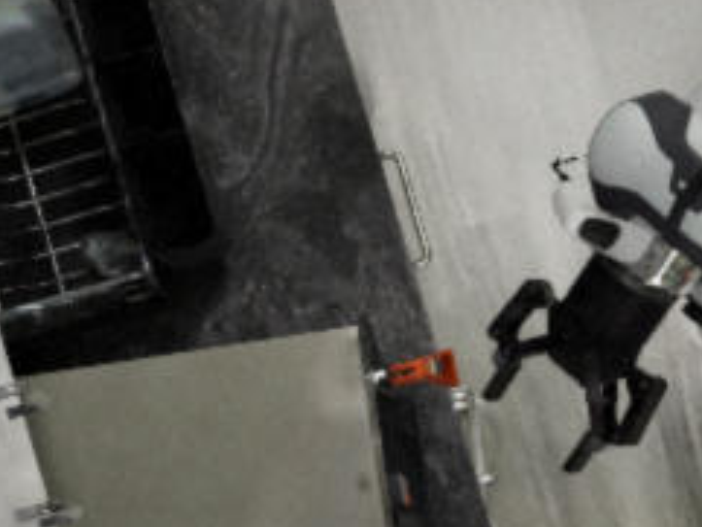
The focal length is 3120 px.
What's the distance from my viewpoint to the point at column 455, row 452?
2.58 m
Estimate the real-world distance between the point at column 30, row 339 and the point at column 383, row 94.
0.97 m
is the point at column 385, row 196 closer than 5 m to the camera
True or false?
true
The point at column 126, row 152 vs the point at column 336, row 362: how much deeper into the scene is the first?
0.34 m
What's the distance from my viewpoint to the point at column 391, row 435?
2.57 m
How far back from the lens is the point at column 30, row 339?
2.58 m
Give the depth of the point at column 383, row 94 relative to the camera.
3.47 m
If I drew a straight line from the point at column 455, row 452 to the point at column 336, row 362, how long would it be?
0.45 m
